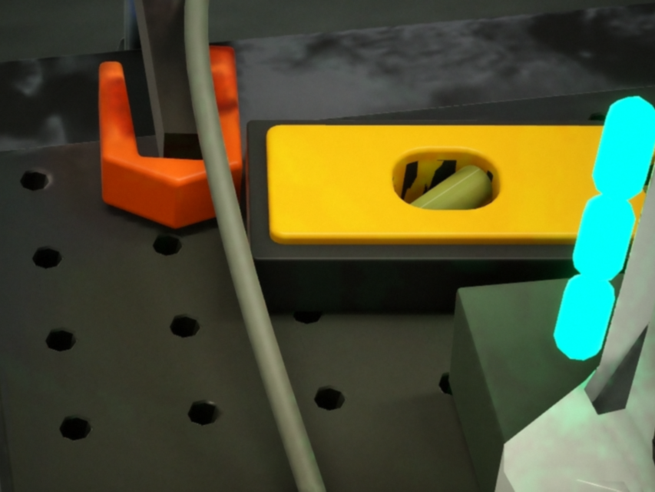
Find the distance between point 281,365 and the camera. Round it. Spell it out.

twenty-one inches

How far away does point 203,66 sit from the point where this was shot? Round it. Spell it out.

twenty-two inches

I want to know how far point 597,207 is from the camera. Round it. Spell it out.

eighteen inches

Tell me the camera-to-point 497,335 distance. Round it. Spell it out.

twenty-one inches

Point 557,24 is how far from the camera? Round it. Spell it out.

twenty-six inches

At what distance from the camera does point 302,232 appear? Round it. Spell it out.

twenty-two inches

